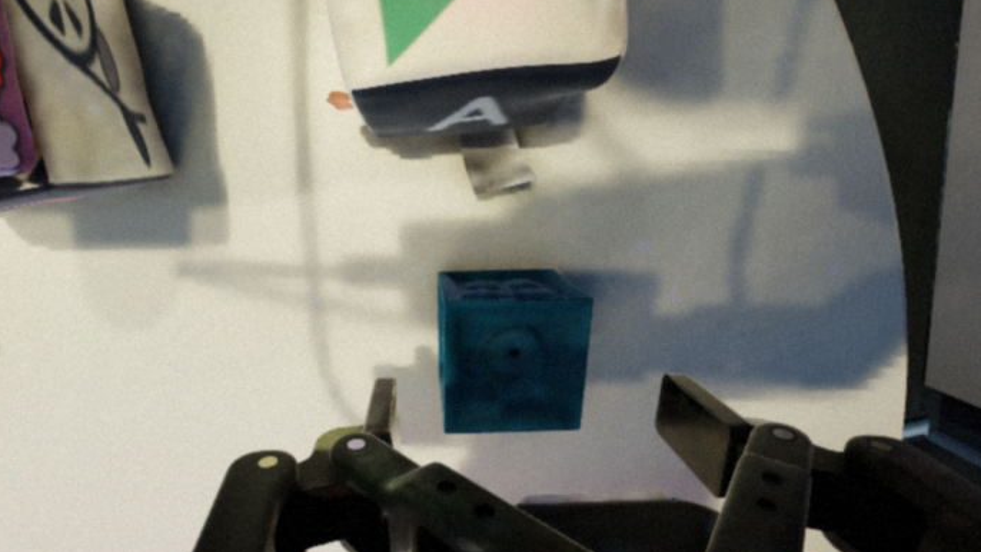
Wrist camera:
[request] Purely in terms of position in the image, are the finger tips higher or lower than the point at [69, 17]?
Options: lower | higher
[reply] lower
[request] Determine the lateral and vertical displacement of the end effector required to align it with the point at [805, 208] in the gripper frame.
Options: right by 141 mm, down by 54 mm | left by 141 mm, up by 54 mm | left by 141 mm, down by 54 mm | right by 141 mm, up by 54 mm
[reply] right by 141 mm, up by 54 mm
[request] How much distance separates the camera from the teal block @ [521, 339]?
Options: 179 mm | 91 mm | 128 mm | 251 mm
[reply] 179 mm
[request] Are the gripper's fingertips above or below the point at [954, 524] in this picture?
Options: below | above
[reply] above
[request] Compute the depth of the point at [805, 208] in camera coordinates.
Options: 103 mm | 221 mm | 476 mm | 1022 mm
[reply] 221 mm
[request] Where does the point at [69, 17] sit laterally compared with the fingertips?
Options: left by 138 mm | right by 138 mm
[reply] left by 138 mm
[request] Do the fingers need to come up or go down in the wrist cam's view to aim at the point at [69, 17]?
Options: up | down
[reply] up
